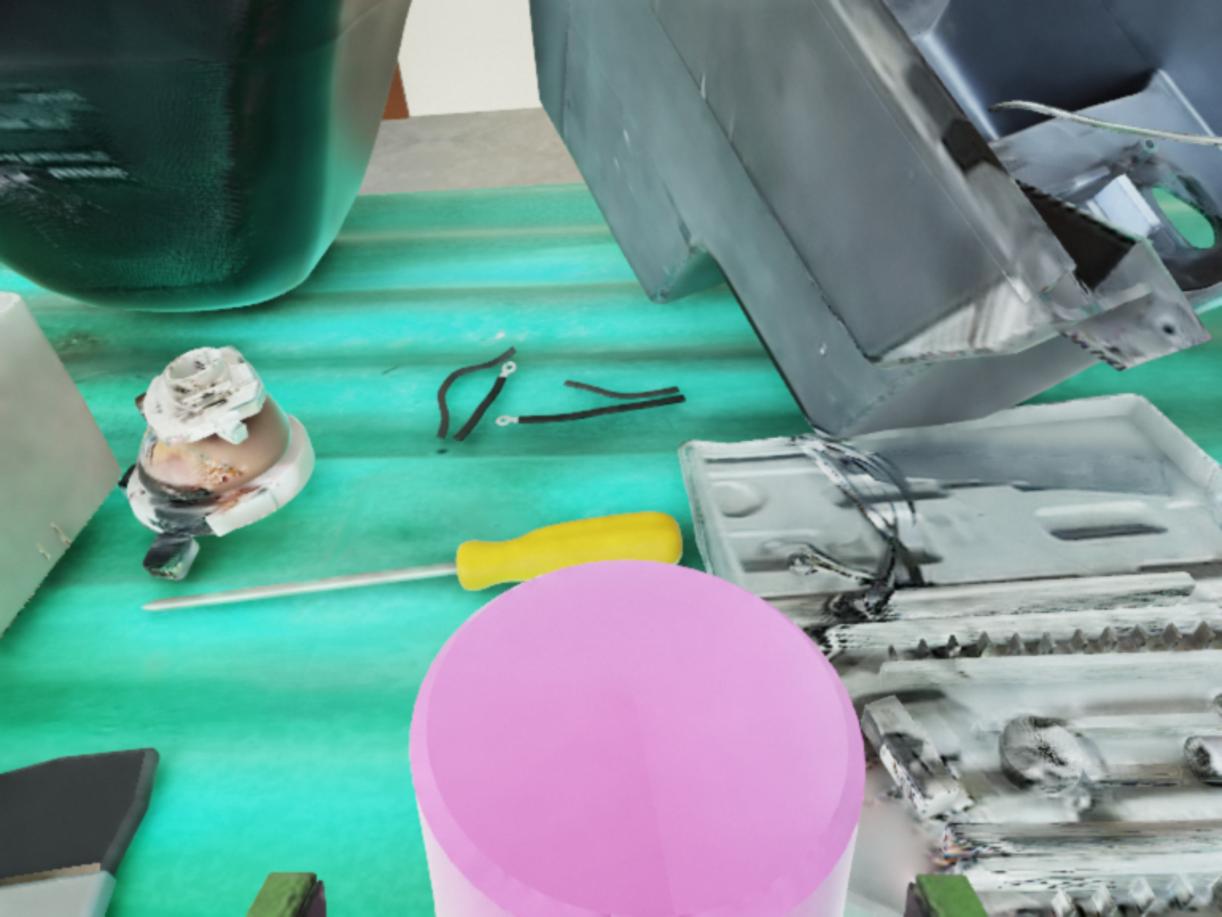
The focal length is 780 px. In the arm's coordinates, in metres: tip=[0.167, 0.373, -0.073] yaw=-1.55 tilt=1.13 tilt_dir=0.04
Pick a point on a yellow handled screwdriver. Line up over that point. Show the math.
Yellow handled screwdriver: at (616, 545)
Spot straight below the gripper: (615, 881)
Offset right in the picture ≈ -0.004 m
Offset up in the picture ≈ 0.185 m
Picture right, in the arm's axes = (cos(yaw), sin(yaw)) = (cos(-1.55), sin(-1.55)) = (0.021, -1.000)
Picture up, in the arm's axes = (-sin(yaw), cos(yaw)) = (1.000, 0.021)
Move = offset right × picture right + offset up × picture up = -0.004 × (0.021, -1.000) + 0.185 × (1.000, 0.021) = (0.185, 0.008) m
Target = tip + move = (0.167, 0.373) + (0.185, 0.008) = (0.352, 0.381) m
Length of the move = √(0.185² + 0.008²) = 0.185 m
Lined up to begin with (within 0.02 m)? 0.185 ≥ 0.02, so no
